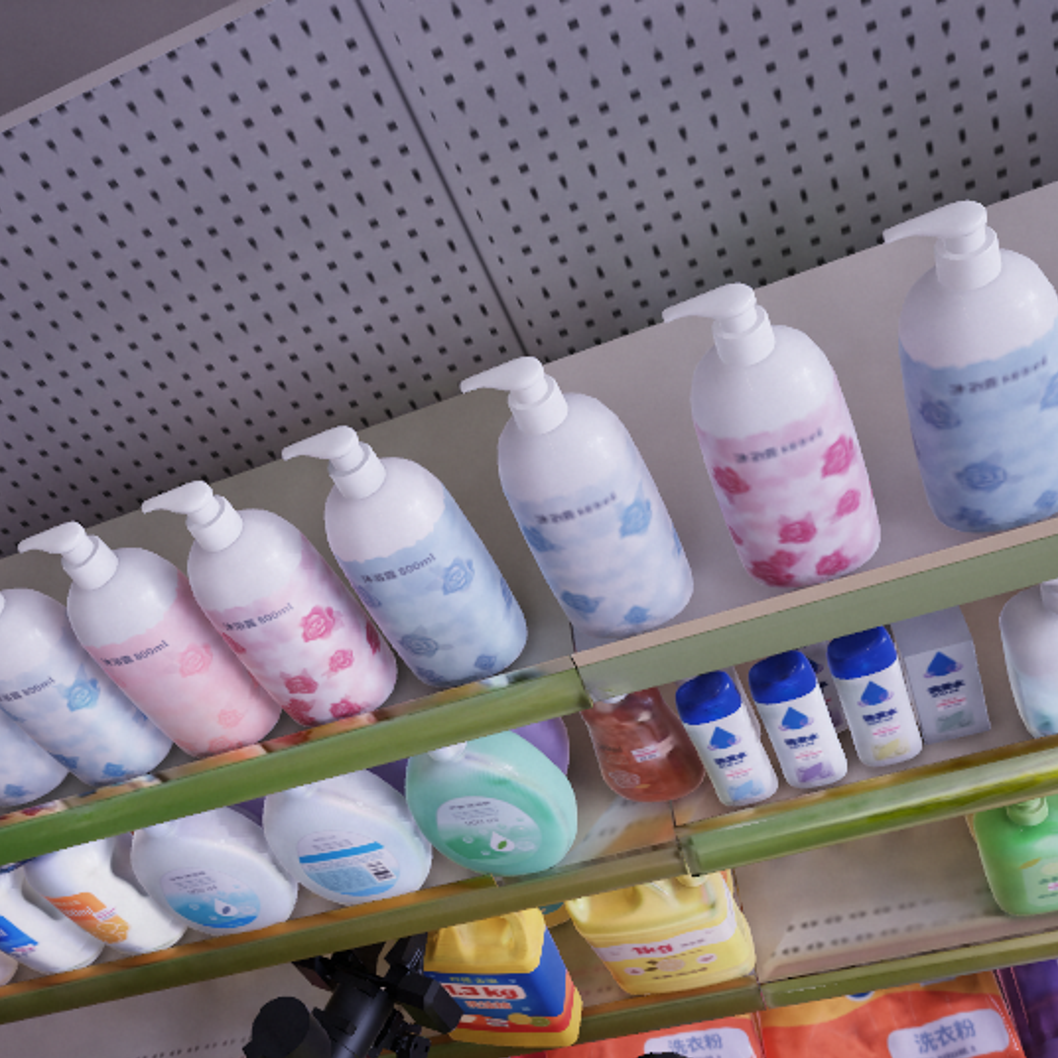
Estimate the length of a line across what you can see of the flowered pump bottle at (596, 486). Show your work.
Actual size: about 9.1 cm
Endpoints: (518, 522), (644, 464)
Size in the image = sqrt((644 - 518)^2 + (522 - 464)^2) = 139 px
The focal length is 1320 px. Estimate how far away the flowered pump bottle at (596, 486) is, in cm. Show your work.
Depth = focal length * actual size / size in the image = 1320 * 9.1 / 139 = 86.4 cm
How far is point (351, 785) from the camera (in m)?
1.152
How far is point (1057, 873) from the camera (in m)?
1.234
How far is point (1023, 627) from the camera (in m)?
0.989
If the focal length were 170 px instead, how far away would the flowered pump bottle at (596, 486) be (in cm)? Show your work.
Depth = focal length * actual size / size in the image = 170 * 9.1 / 139 = 11.1 cm
